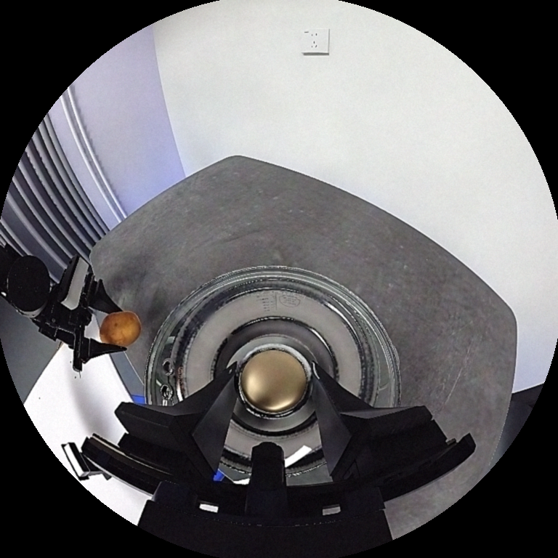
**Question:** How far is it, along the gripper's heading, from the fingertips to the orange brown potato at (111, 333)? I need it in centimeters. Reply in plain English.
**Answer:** Measured along the approach axis, the fingertips are short of the orange brown potato at (111, 333) by 8.9 cm.

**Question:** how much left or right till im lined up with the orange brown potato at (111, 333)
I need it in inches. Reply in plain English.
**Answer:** Measured sideways from the fingers, the position of the orange brown potato at (111, 333) is 10.1 in left.

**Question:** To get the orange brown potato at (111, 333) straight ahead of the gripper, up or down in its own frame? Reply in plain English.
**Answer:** To aim directly at the orange brown potato at (111, 333), the end effector must shift, in its own frame, down.

